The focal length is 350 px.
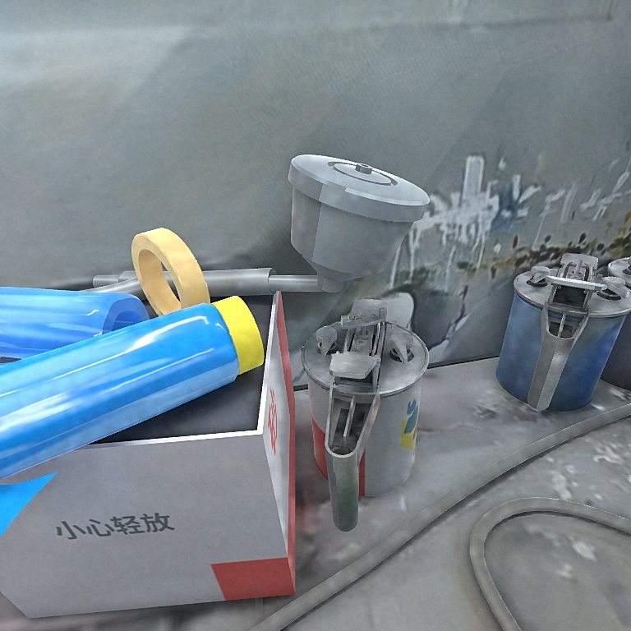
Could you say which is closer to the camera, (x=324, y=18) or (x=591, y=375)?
(x=324, y=18)

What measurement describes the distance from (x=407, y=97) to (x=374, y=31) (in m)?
0.06

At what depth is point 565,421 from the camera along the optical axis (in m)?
0.41

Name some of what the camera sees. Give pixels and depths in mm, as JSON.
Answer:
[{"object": "blue film roll", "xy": [162, 352], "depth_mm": 184}, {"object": "grey spray gun cup", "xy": [348, 203], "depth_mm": 214}, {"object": "air hose", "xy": [476, 482], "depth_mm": 327}, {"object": "beige tape roll", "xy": [192, 277], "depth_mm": 245}, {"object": "blue paint can", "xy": [546, 359], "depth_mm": 332}]

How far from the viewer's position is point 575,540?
0.30 m

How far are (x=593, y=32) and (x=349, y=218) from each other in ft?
1.12

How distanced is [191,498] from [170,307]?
0.490 feet

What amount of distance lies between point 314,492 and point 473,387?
25.1 cm

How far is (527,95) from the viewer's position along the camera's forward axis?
356mm

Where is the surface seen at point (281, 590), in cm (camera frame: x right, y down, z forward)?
(-2.6, 21.2, 27.3)

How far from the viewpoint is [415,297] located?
449mm

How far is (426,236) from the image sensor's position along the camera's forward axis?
1.349 feet

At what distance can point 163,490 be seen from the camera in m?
0.21

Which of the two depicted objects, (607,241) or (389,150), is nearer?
(389,150)

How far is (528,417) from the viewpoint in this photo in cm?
41.4

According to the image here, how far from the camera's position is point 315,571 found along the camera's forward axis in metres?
0.29

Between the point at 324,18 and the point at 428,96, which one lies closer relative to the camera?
the point at 324,18

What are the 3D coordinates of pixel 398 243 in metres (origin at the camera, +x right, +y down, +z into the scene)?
(0.059, -0.051, 0.252)
